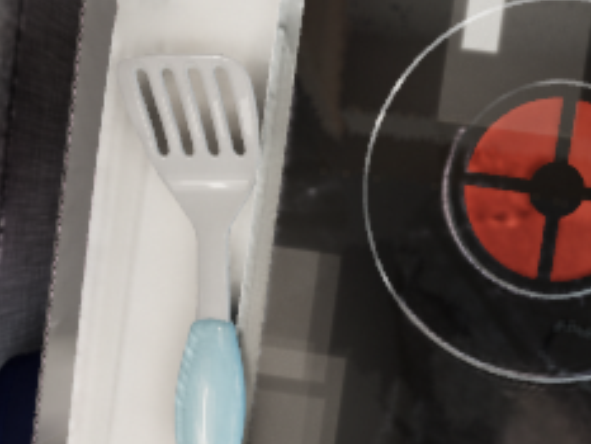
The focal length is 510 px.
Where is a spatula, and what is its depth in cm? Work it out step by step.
Position in the image: (221, 196)
Edges: (180, 53), (241, 438)
Size in pixels = sqrt((241 - 180)**2 + (438 - 53)**2) = 390 px
Real size ~ 10.7 cm
Distance from the camera = focal length * real size / size in pixels = 510 * 10.7 / 390 = 14.0 cm
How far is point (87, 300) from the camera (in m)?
0.154
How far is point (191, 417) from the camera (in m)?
0.140
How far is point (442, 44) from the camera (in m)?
0.142
